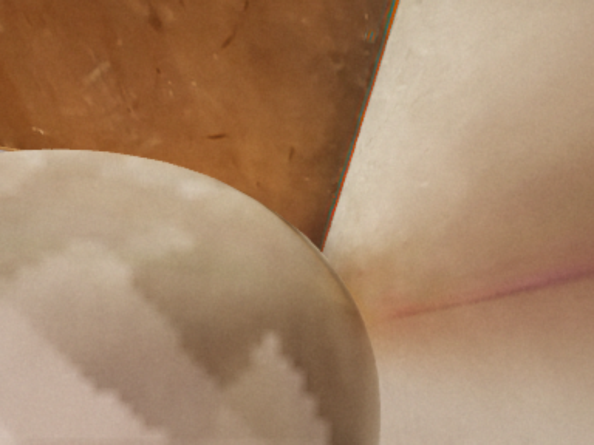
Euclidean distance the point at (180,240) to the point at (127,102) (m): 0.15
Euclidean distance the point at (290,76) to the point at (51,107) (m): 0.16
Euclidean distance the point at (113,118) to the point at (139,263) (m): 0.16
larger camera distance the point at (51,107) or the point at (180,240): point at (51,107)
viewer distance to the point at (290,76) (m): 0.16
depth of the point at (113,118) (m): 0.16
